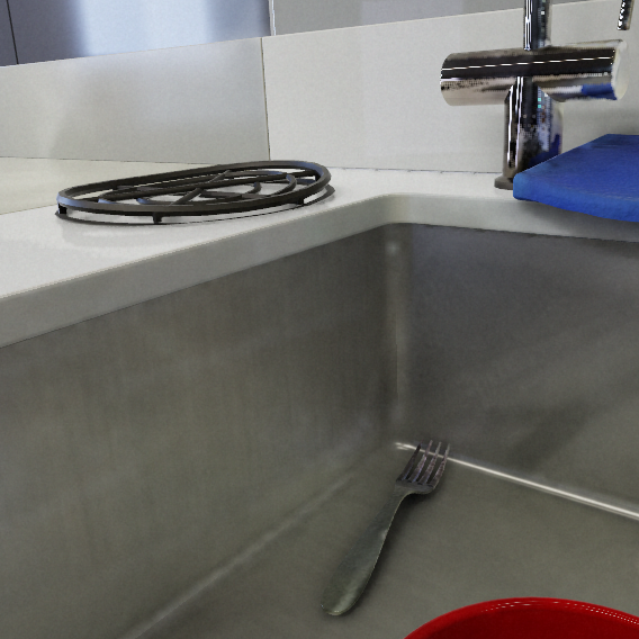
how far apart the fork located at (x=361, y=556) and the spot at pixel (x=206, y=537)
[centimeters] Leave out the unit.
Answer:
7.9
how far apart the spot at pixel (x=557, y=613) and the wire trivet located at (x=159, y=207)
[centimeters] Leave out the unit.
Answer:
26.7
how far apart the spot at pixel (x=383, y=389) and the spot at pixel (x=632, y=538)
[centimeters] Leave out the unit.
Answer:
16.7
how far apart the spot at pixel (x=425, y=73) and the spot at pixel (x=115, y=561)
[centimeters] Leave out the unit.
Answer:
37.3
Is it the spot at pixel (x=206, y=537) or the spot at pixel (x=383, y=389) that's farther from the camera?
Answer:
spot at pixel (x=383, y=389)
